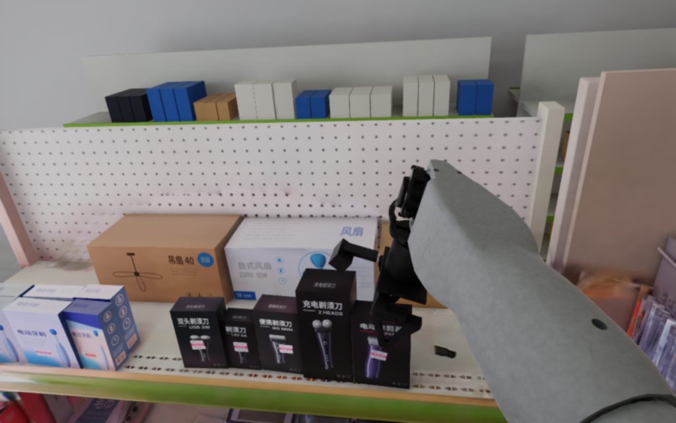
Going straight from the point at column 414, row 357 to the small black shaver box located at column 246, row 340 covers 28.5 cm.
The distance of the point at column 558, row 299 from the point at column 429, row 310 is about 54.1 cm.
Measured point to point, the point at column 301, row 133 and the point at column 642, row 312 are 69.6 cm apart.
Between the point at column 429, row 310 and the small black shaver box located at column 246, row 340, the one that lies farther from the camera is the point at column 429, row 310.
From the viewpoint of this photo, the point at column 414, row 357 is 73.0 cm away.
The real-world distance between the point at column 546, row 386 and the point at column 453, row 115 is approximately 200.8 cm.
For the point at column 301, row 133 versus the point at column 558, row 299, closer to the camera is the point at column 558, row 299.
